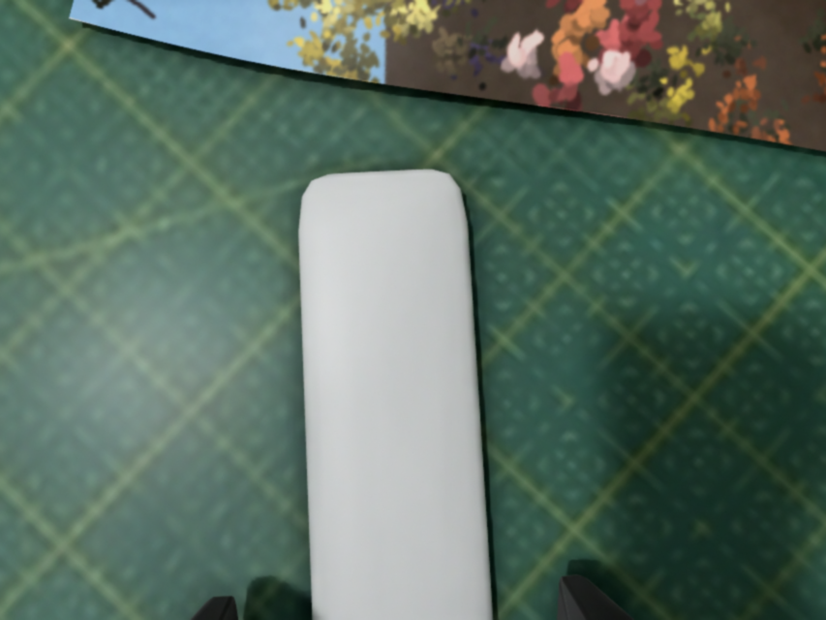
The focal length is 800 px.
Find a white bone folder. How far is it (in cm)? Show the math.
Location: (401, 512)
Opposite edges: (304, 400), (478, 393)
Size in the image = √((478 − 304)² + (400 − 393)²) = 174 px
Actual size ≈ 2.4 cm
Distance = focal length × actual size ÷ size in the image = 800 × 2.4 ÷ 174 = 11.0 cm
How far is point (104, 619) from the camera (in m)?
0.111
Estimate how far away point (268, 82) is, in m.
0.118
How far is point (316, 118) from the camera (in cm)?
11.7
